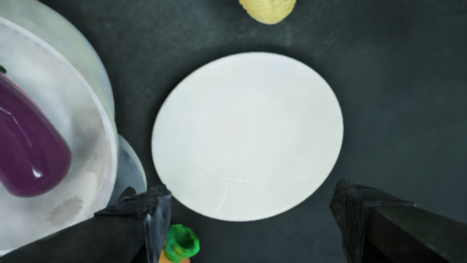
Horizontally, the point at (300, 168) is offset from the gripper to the right.
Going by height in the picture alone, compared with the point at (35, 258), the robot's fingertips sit higher.
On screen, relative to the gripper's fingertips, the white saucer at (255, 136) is higher.
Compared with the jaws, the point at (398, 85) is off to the right.
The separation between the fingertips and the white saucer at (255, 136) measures 10.0cm.
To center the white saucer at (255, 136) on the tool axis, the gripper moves 0.8cm to the right and 3.2cm down.
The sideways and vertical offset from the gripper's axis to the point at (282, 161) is 2.3cm to the right and 4.8cm down.
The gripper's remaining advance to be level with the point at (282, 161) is 9.7cm.
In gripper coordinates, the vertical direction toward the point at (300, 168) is down.
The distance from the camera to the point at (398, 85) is 24.5cm.
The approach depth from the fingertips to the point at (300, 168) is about 9.5cm.
